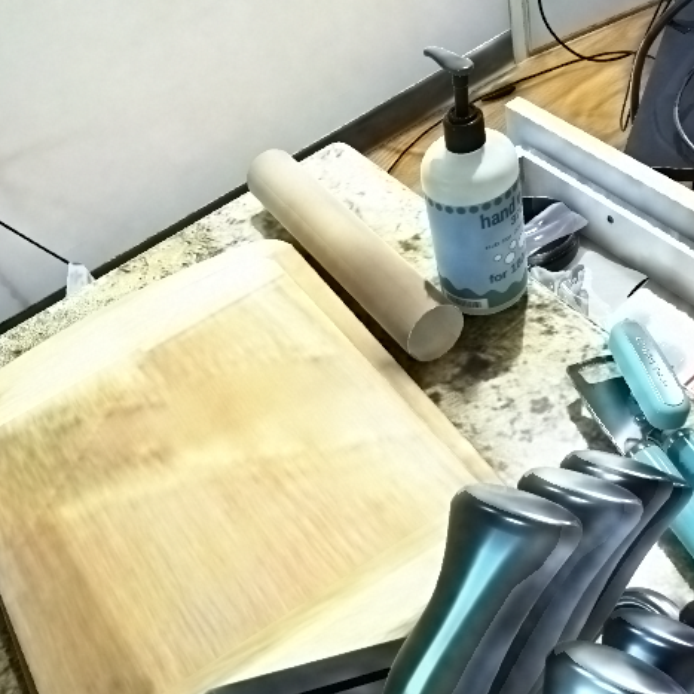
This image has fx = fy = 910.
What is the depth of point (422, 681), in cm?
21.1
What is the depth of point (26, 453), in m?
0.648
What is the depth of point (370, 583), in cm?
52.8
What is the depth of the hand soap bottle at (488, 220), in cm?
63.9
